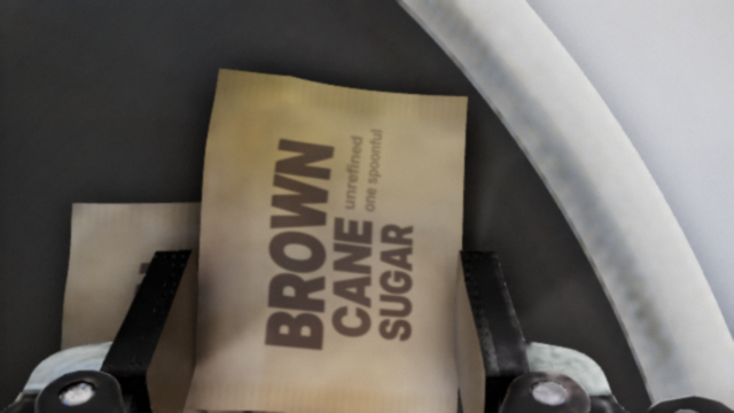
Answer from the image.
If I'm looking through this camera, how far away is pixel [421, 373]?
I'd say 6.5 in.

Estimate how far from the lens pixel [54, 195] is.
Maybe 7.1 in.

What depth would a depth sensor at the camera report for pixel [244, 363]?
It's roughly 6.4 in from the lens.

Tell me the distance from the camera to pixel [120, 121].
7.1 in, roughly.

How far is pixel [265, 348] from me, looking through this camera?
Roughly 6.4 in from the viewpoint.

Could you work out the distance between pixel [270, 186] and pixel [244, 363]?
The distance is about 1.3 in.

Please report the distance between the lens and pixel [240, 221].
Around 6.5 in.

What's the z-distance of pixel [270, 186] from the camera?
Depth: 6.5 in.

